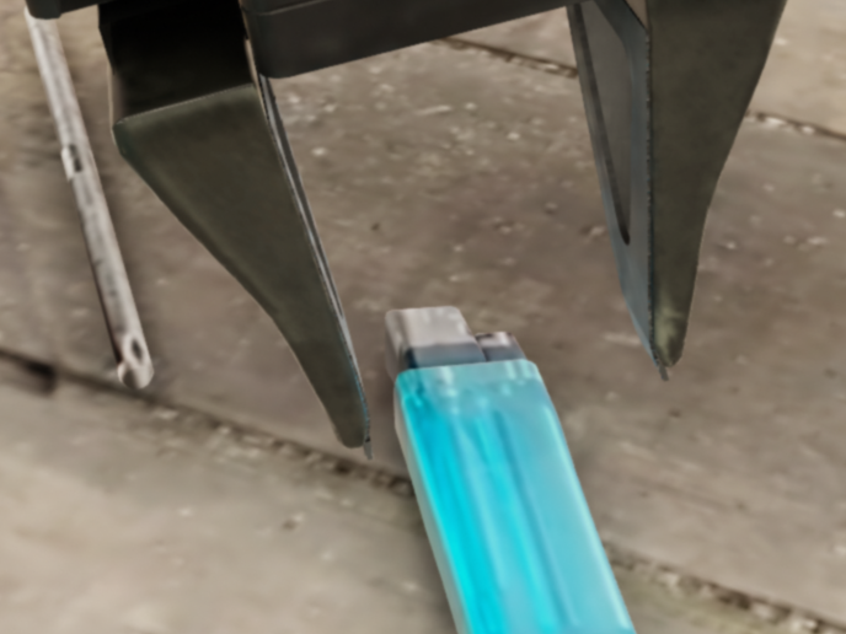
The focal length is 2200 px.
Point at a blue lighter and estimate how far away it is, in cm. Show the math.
Pixel: (507, 603)
Opposite edges: (425, 527), (579, 482)
Apparent size = sqrt((579 - 425)^2 + (527 - 482)^2) = 160 px
True size ≈ 2.4 cm
Distance = focal length * true size / apparent size = 2200 * 2.4 / 160 = 33.0 cm
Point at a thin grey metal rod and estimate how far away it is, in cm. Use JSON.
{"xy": [76, 161], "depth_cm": 42.0}
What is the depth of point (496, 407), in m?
0.348
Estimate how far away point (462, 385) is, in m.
0.352
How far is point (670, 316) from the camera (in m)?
0.324
